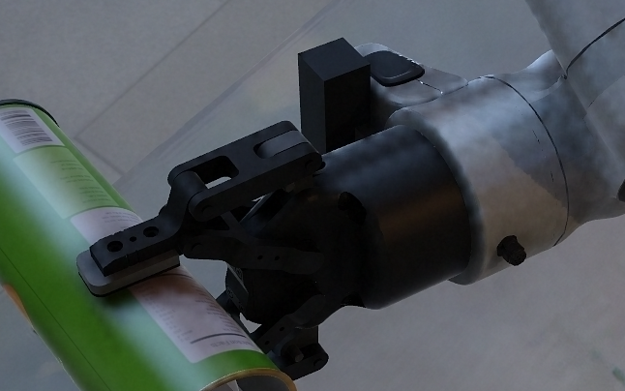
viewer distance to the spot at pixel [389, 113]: 25.5 inches
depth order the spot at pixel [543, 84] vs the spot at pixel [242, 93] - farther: the spot at pixel [242, 93]
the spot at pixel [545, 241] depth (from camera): 24.6 inches
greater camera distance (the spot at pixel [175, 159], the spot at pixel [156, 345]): the spot at pixel [175, 159]
